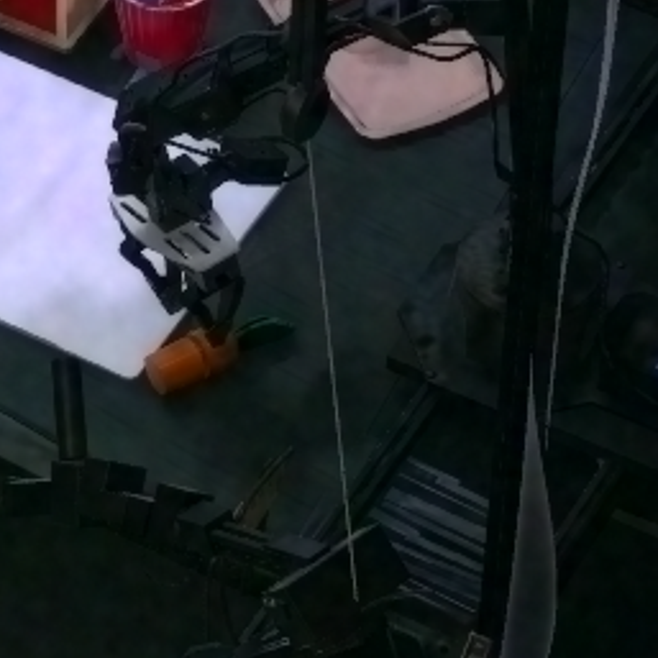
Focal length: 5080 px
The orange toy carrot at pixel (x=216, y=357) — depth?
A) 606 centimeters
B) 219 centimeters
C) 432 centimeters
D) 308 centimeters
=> C) 432 centimeters
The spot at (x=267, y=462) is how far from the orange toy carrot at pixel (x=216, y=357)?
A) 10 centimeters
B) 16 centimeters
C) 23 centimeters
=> A) 10 centimeters
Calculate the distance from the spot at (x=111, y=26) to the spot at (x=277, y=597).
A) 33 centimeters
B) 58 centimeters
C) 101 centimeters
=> C) 101 centimeters
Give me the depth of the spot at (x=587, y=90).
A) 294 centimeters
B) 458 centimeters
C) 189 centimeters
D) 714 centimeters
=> B) 458 centimeters
